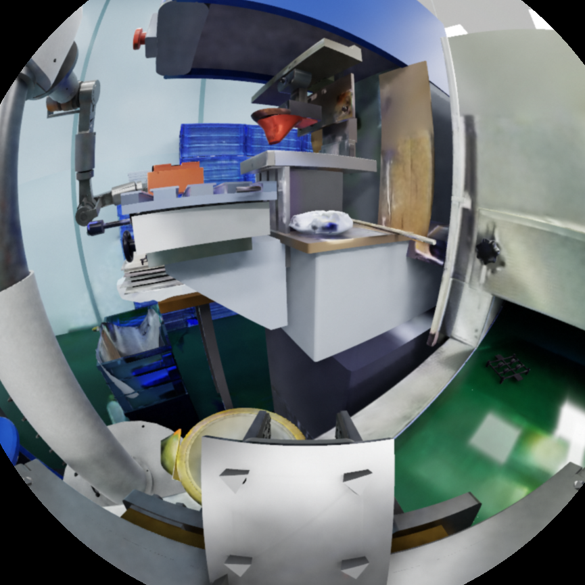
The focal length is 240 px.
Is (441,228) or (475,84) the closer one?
(475,84)

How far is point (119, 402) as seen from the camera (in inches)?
26.69

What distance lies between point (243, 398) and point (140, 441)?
24.24 inches

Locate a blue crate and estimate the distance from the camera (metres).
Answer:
(135, 377), 0.706 metres

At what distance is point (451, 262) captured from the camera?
11.99 inches

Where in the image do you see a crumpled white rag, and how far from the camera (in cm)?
[327,219], 29.9 cm

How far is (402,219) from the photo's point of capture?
38.1cm

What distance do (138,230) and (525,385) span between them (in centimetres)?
48.7

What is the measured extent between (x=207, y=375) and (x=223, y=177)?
4.306 feet

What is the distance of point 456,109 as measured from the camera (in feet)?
0.695

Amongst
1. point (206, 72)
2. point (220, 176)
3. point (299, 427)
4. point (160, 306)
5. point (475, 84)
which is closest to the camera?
point (475, 84)

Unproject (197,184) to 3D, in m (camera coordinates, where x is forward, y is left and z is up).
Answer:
(0.183, 0.084, 0.092)

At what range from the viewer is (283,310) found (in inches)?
15.01

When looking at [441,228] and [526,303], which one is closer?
[526,303]

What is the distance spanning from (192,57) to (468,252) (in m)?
0.540

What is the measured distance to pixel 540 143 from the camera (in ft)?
0.444

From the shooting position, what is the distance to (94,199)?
1.956 ft

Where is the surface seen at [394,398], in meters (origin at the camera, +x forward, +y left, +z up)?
(0.235, -0.112, -0.121)

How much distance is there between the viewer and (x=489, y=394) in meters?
0.209
